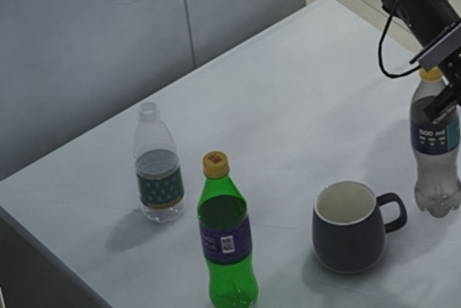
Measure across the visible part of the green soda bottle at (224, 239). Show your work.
True span ≈ 6.1 cm
Edge pixels: (201, 243), (251, 236)
Span in the image = sqrt((251 - 201)^2 + (243 - 236)^2) = 50 px
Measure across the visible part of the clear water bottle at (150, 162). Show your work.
True span ≈ 5.8 cm
Edge pixels: (134, 165), (178, 158)
Span in the image = sqrt((178 - 134)^2 + (165 - 158)^2) = 45 px
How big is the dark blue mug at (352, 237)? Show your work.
True span ≈ 11.1 cm
Edge pixels: (342, 272), (367, 187)
Span in the image = sqrt((367 - 342)^2 + (272 - 187)^2) = 89 px
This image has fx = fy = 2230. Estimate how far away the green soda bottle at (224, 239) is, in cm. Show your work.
Depth = focal length * true span / span in the image = 2230 * 6.1 / 50 = 272.1 cm
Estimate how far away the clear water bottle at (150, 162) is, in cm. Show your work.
Depth = focal length * true span / span in the image = 2230 * 5.8 / 45 = 287.4 cm
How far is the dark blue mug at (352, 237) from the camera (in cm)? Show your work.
Depth = focal length * true span / span in the image = 2230 * 11.1 / 89 = 278.1 cm
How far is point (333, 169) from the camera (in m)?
2.961
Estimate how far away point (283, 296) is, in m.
2.785
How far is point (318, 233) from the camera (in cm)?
277.9
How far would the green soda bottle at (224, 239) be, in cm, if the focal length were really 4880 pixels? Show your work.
Depth = focal length * true span / span in the image = 4880 * 6.1 / 50 = 595.4 cm
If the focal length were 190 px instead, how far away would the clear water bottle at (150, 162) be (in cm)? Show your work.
Depth = focal length * true span / span in the image = 190 * 5.8 / 45 = 24.5 cm
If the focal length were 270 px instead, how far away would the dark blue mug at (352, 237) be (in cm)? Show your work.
Depth = focal length * true span / span in the image = 270 * 11.1 / 89 = 33.7 cm
